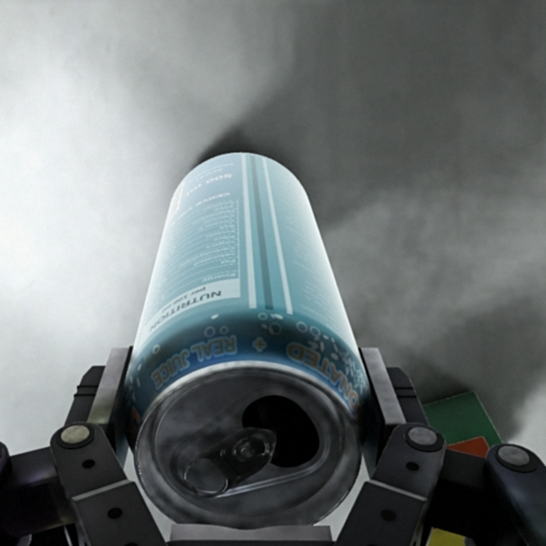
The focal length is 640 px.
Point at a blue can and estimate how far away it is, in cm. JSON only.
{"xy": [255, 330], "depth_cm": 14.6}
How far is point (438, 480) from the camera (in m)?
0.14
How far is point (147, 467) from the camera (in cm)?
15.5
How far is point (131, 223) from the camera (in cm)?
30.8
